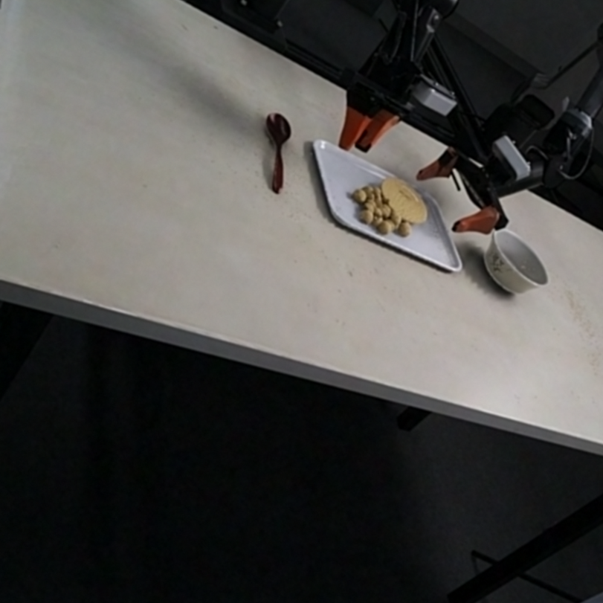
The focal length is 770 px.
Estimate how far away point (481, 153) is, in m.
1.613
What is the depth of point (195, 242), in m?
0.853
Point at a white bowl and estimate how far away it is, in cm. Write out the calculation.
Pixel: (508, 256)
Edge pixels: (490, 242), (536, 288)
Apparent size = sqrt((536 - 490)^2 + (288 - 242)^2) = 65 px
Actual size ≈ 10.8 cm
Distance = focal length * actual size / apparent size = 770 * 10.8 / 65 = 127.9 cm
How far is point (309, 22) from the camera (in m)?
1.552
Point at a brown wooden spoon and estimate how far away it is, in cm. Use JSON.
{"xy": [275, 131], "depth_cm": 112.5}
